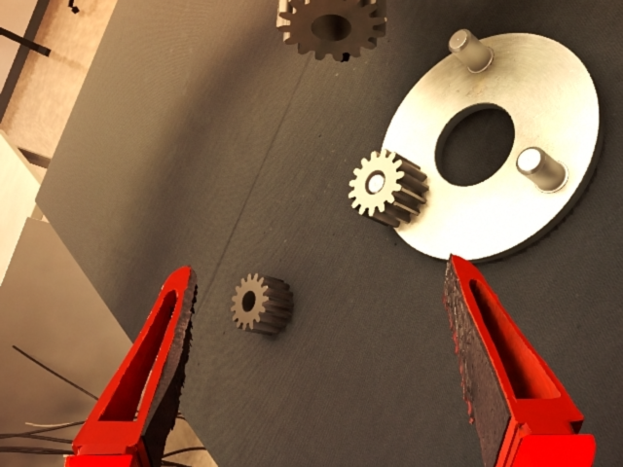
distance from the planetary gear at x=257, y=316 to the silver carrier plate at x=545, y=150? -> Roughly 214 mm
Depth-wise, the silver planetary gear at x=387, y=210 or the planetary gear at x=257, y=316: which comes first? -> The silver planetary gear
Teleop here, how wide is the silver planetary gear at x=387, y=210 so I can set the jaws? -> Roughly 44 mm
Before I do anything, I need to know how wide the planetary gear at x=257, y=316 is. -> Roughly 44 mm
